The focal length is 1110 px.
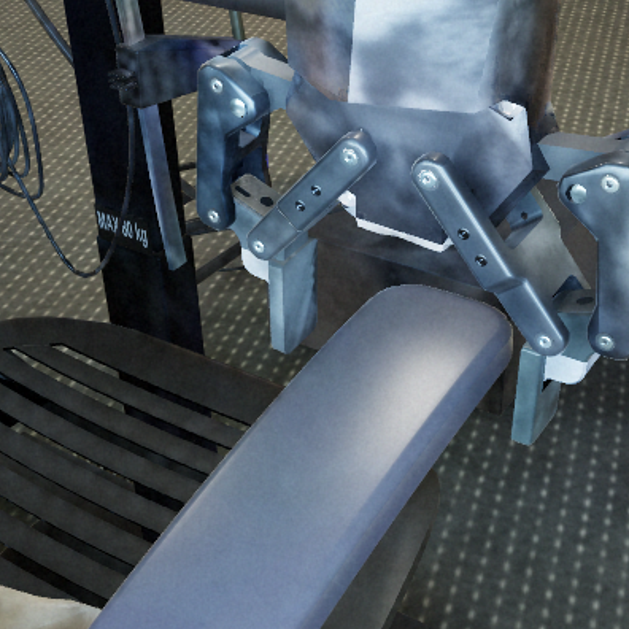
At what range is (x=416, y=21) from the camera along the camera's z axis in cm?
26.9

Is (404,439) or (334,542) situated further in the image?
(404,439)

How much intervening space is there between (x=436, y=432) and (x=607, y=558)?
0.965m

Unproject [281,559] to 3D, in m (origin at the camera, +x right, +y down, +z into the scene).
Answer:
(-0.009, 0.065, 0.293)

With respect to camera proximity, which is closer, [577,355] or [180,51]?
[577,355]

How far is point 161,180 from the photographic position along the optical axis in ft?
2.520

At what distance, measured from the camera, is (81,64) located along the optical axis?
0.881 m

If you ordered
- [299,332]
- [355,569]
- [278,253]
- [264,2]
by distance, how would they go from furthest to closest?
[264,2], [299,332], [278,253], [355,569]

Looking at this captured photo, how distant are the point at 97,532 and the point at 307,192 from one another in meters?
0.407

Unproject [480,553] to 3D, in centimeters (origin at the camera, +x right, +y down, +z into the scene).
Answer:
(18.1, 26.0, 121.2)

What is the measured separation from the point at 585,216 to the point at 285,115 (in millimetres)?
1928

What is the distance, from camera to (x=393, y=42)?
272 millimetres

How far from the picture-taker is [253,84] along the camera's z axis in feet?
1.107

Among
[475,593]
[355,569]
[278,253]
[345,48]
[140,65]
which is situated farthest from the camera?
[475,593]

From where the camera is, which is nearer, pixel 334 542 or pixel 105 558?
pixel 334 542

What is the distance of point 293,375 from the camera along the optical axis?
1475 millimetres

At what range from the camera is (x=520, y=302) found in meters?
0.317

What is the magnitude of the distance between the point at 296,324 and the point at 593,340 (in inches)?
4.52

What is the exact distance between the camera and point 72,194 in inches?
75.92

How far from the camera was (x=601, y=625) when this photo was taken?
1.142 meters

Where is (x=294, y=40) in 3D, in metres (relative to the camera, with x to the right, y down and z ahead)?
(-0.005, -0.073, 0.297)

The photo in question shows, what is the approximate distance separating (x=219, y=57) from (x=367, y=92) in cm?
7.7

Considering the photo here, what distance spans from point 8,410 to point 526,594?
0.638m
